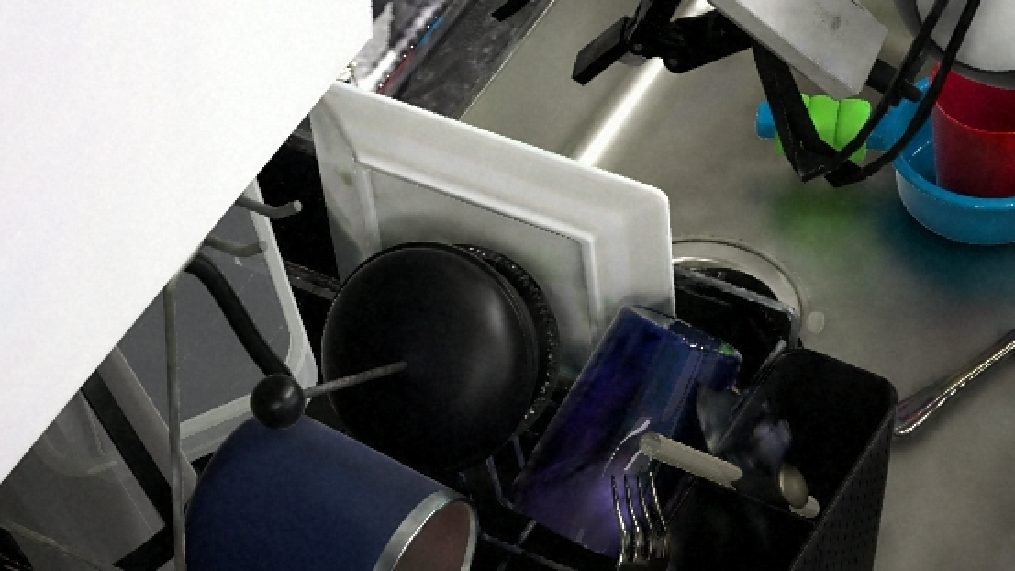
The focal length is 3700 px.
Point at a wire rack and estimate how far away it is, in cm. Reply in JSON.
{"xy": [178, 555], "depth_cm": 153.8}
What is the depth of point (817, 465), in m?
1.709
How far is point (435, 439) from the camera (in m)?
1.633
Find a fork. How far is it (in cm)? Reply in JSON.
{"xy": [667, 540], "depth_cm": 155.7}
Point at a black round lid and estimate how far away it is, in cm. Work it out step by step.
Position in the image: (465, 349)
Endpoints: (325, 322), (554, 390)
Size in pixels = √((554 - 325)² + (390 - 322)²) = 239 px
Actual size ≈ 11.2 cm
Depth = focal length × actual size / size in pixels = 3700 × 11.2 / 239 = 173.4 cm
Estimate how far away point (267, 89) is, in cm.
130.3
